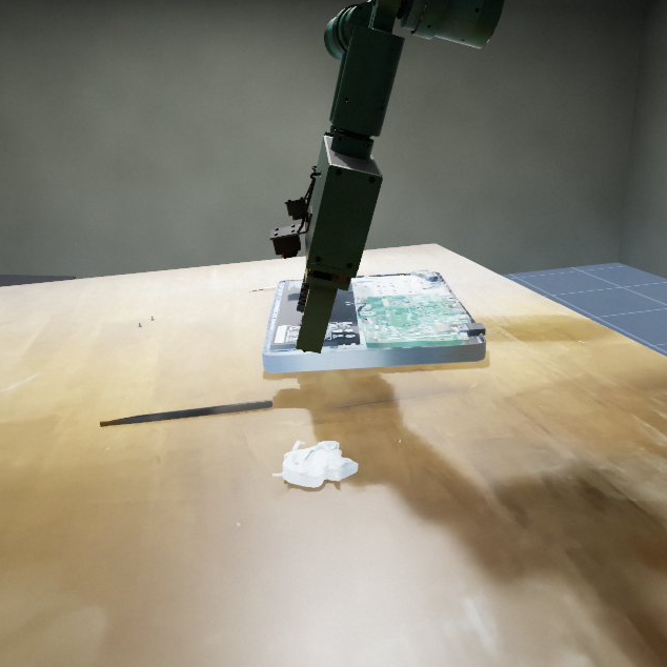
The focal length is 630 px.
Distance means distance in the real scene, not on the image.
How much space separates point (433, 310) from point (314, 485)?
1.075 ft

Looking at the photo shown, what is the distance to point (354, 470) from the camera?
1.385 feet

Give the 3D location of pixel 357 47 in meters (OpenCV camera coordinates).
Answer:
(0.019, -0.229, 0.511)

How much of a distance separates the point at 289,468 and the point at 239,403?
0.12 meters

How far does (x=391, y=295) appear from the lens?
0.78 m

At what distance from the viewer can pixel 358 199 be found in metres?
0.50

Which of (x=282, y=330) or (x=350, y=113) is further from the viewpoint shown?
(x=282, y=330)

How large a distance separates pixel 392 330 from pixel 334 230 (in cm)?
15.4

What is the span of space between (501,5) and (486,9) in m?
0.01

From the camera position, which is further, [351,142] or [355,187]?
[351,142]

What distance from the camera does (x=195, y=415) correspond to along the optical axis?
1.707 ft

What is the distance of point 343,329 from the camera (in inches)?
25.31

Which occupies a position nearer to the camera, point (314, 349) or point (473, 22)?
point (473, 22)

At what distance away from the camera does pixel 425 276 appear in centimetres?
83.5

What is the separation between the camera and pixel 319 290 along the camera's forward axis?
56.1 cm

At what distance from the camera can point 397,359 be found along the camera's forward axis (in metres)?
0.59

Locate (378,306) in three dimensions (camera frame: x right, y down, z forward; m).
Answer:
(0.051, -0.031, 0.714)
